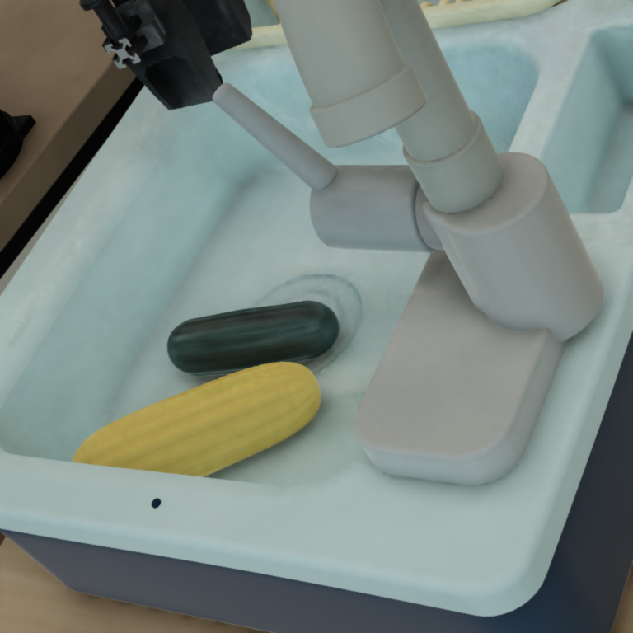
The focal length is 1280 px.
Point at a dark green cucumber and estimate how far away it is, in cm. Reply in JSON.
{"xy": [191, 354], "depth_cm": 49.9}
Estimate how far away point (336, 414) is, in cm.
46.9
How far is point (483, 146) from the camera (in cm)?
33.4
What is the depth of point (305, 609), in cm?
41.1
